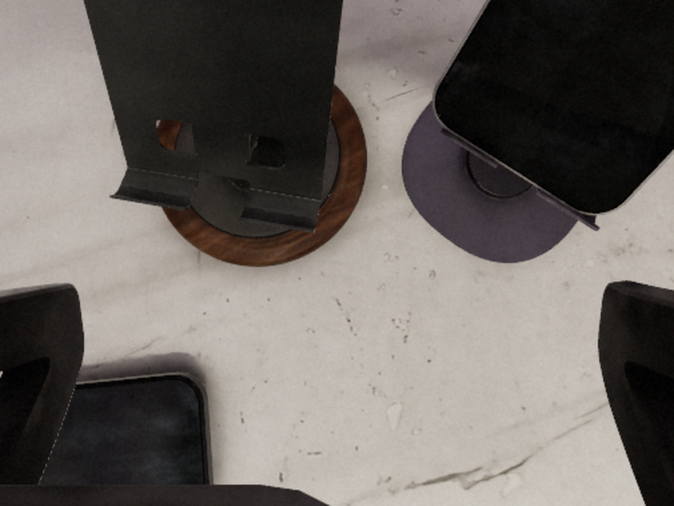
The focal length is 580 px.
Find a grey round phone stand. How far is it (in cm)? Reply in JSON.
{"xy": [470, 212], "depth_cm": 25.5}
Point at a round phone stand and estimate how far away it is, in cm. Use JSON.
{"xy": [246, 102], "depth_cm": 17.2}
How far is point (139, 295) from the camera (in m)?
0.251
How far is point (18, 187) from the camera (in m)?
0.258
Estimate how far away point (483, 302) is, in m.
0.251
